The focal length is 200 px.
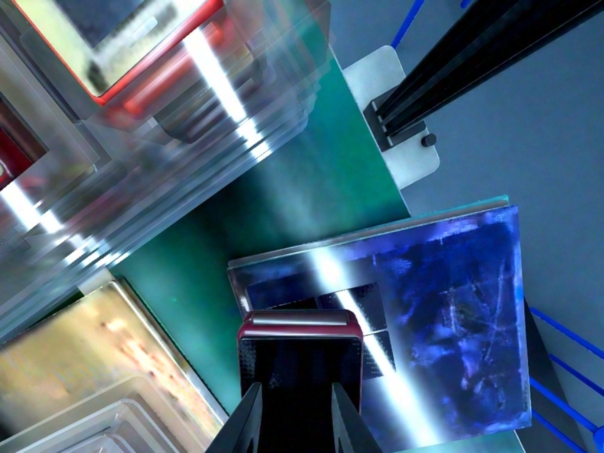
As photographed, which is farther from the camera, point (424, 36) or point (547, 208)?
point (547, 208)

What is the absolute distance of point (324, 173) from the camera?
0.601 ft

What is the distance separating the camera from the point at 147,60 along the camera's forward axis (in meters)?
0.062

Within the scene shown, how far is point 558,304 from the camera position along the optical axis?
1027 mm

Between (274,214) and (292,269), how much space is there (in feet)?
0.180

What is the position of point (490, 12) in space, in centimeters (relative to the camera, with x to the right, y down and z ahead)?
(24.8, -28.1, 26.2)

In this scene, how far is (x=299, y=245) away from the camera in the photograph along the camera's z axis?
18.8cm

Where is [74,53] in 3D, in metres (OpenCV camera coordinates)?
(-0.070, -0.053, 0.061)

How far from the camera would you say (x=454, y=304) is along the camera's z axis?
19.0 centimetres

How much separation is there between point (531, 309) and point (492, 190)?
665 mm

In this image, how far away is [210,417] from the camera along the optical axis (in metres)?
0.214

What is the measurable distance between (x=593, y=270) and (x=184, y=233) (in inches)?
70.09

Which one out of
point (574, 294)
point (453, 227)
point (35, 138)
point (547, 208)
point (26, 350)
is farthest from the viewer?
point (574, 294)

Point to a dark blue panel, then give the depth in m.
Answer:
(437,317), 0.192 m

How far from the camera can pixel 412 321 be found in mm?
193

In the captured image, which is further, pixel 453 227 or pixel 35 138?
pixel 453 227

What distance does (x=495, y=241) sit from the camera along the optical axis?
180 mm

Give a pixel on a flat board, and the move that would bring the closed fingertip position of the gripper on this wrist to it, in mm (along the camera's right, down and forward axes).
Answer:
(74, 347), offset (-225, 51, 116)

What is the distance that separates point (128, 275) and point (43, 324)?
9.1cm
